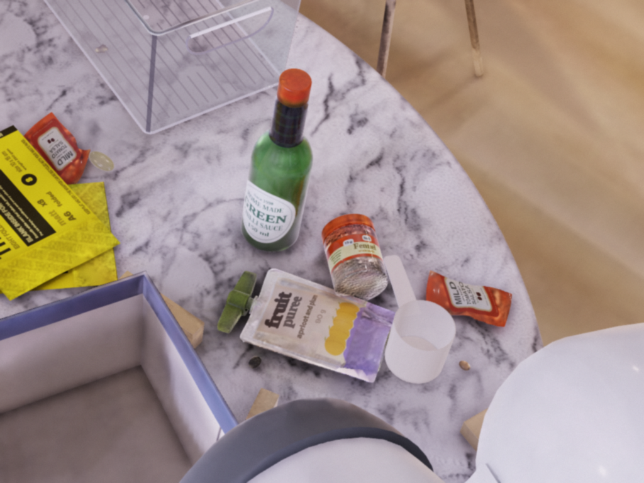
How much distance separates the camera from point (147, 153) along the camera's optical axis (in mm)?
1257

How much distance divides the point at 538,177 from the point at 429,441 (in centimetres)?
124.9

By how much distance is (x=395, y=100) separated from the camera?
133.5 centimetres

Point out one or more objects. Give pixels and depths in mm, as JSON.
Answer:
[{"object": "white plastic scoop", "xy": [416, 357], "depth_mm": 1123}, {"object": "translucent oval disc", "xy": [100, 159], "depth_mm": 1233}, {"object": "fruit puree pouch", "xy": [298, 325], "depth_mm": 1143}, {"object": "red lidded jar", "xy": [363, 266], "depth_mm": 1158}, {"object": "green bottle", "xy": [268, 223], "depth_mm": 1179}, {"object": "red packet", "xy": [476, 299], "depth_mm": 1196}]

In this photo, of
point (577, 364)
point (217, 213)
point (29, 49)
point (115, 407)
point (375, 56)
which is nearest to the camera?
point (577, 364)

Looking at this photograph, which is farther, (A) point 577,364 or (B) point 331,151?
(B) point 331,151

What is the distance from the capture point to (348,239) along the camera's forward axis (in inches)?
46.25

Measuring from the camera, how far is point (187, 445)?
3.521 feet

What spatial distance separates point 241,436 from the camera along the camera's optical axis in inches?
21.07

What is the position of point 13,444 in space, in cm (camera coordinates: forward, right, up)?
(106.8, -22.1, -14.6)

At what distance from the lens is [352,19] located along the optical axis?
2.478m

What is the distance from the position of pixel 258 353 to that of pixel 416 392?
4.91 inches

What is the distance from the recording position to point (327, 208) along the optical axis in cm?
124.7

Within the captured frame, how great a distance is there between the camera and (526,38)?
2.509m

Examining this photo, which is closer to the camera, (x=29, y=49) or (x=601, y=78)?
(x=29, y=49)

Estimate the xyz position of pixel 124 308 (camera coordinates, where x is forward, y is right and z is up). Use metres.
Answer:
(1.055, -0.139, -0.047)

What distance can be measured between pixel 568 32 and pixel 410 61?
0.296 meters

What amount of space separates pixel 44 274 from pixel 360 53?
1.345 m
